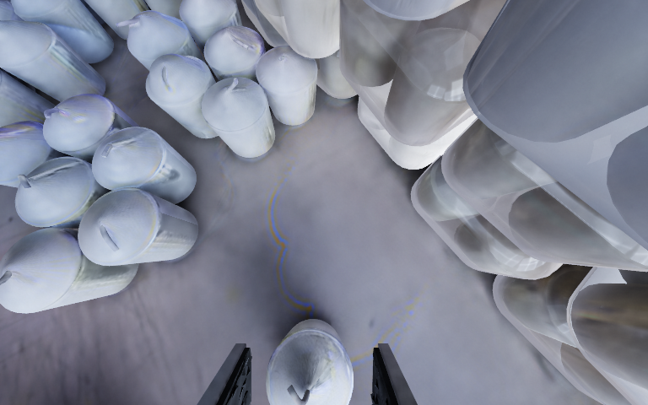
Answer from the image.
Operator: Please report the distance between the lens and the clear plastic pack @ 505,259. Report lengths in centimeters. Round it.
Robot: Looks like 10 cm.
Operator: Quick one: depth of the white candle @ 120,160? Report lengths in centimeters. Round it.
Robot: Close to 11 cm.
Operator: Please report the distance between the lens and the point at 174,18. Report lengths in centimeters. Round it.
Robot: Close to 14 cm.
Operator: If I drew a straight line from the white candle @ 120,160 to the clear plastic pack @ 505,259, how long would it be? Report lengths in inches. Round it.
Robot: I get 8 in.
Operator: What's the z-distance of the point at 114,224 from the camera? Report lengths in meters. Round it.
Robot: The depth is 0.10 m.
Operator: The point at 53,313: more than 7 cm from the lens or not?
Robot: yes
